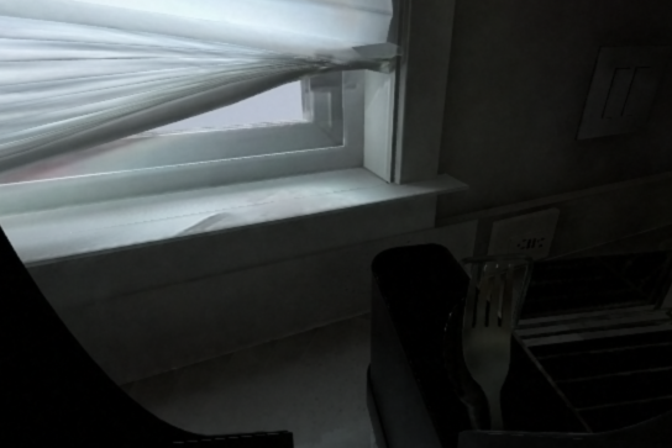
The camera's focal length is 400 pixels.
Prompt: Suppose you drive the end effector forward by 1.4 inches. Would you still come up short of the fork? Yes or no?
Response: Yes.

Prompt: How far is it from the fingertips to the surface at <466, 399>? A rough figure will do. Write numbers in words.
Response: Four inches.

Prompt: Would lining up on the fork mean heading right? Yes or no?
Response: Yes.

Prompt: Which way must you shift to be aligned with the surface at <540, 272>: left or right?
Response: Right.

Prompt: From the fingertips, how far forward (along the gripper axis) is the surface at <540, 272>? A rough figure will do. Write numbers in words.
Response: Nine inches.

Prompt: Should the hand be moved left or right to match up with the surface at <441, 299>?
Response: Right.

